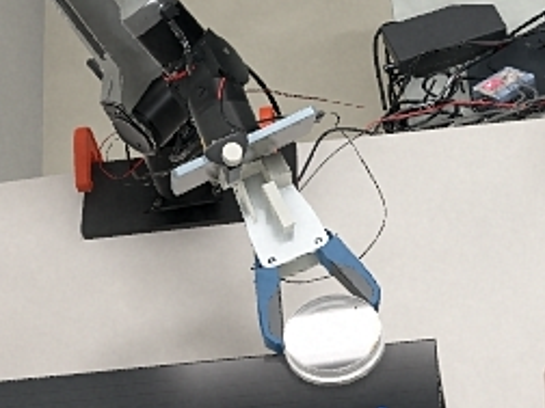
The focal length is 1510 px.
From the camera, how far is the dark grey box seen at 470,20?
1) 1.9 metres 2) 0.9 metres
1) 1.9 metres
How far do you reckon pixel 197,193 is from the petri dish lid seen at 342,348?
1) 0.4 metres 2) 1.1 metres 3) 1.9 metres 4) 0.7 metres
1) 0.4 metres
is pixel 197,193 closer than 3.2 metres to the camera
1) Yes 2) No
1) Yes
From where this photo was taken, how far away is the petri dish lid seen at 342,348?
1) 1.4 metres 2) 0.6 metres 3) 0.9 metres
1) 1.4 metres
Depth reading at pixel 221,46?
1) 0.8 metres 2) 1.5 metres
2) 1.5 metres
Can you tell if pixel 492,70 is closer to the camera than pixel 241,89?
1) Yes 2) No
2) No
